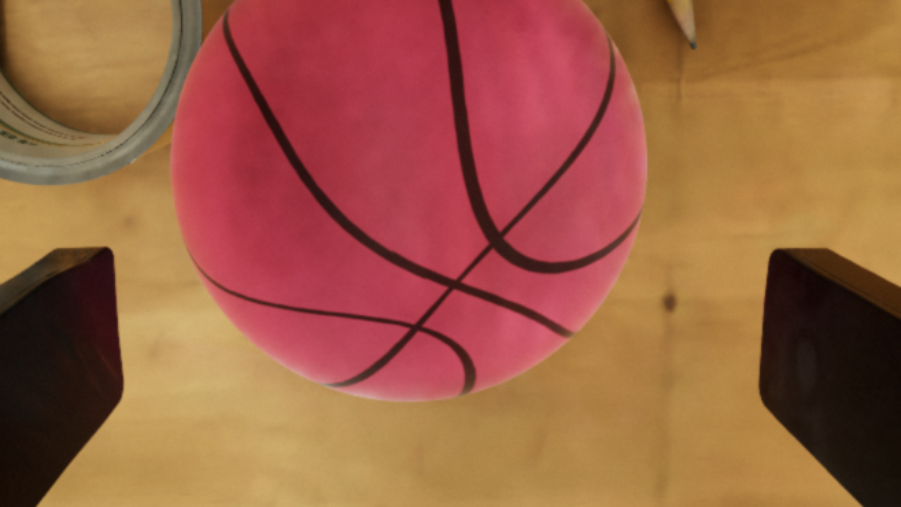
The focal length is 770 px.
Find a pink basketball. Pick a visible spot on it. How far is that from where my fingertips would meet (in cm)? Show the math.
Where the fingertips would meet: pixel (438, 279), depth ≈ 11.4 cm
Pink basketball: pixel (392, 178), depth ≈ 14.2 cm
Ahead = object depth - fingertip depth = 14.2 - 11.4 = 2.8 cm
Right of the fingertips ≈ -0.7 cm
Down from the fingertips ≈ -1.4 cm
Total distance = √(ahead² + right² + down²) = √(2.8² + (-0.7)² + (-1.4)²) = 3.2 cm
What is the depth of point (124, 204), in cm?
26.4
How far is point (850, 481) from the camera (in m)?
0.08
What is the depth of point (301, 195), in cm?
14.6
